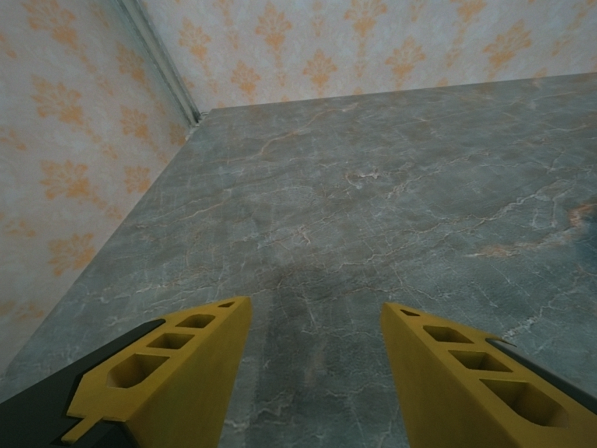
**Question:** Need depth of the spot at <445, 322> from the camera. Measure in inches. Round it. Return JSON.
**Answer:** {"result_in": 3}

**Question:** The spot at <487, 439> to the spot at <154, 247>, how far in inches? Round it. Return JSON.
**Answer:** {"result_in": 10}

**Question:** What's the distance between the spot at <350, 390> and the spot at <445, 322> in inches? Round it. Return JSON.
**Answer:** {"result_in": 3}

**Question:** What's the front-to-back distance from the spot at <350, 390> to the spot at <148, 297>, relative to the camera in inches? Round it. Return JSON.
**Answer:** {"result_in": 2}

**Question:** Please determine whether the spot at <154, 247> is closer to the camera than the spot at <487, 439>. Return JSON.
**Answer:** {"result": false}

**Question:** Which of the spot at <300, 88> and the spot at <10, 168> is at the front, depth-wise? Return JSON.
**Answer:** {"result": "spot at <10, 168>"}

